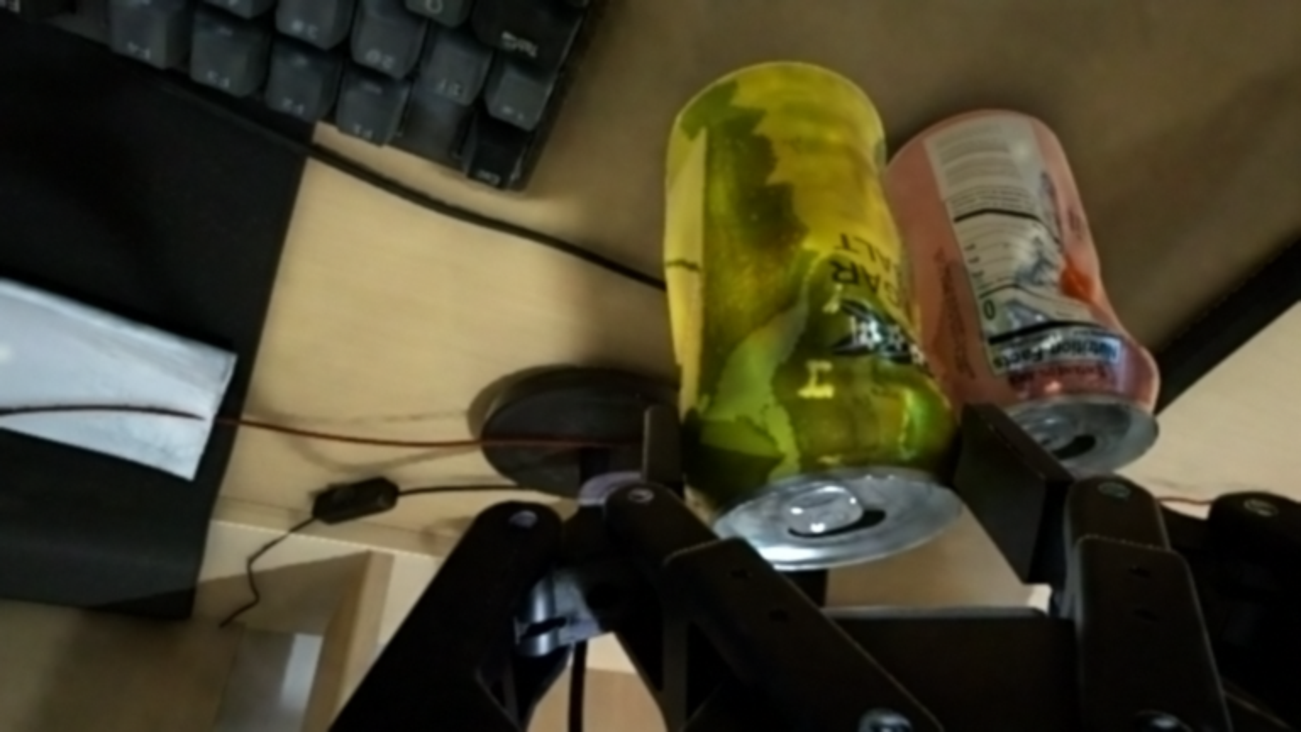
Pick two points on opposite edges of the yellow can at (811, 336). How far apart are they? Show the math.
Physical size ~ 12.4 cm
Edges: (786, 62), (832, 565)
Size in the image = sqrt((832 - 786)**2 + (565 - 62)**2) = 505 px
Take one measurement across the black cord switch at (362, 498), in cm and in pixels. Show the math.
Physical size ~ 6.1 cm
Edges: (311, 511), (399, 490)
Size in the image = sqrt((399 - 311)**2 + (511 - 490)**2) = 90 px
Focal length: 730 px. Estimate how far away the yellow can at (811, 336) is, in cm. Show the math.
Distance from the camera = focal length * physical size / size in the image = 730 * 12.4 / 505 = 17.9 cm
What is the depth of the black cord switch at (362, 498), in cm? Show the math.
Distance from the camera = focal length * physical size / size in the image = 730 * 6.1 / 90 = 49.5 cm
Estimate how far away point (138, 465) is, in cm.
44.1
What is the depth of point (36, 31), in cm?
22.7
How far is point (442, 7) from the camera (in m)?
0.19
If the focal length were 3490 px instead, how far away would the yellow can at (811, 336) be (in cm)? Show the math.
Distance from the camera = focal length * physical size / size in the image = 3490 * 12.4 / 505 = 85.7 cm
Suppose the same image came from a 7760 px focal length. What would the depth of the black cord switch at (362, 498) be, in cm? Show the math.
Distance from the camera = focal length * physical size / size in the image = 7760 * 6.1 / 90 = 526.0 cm
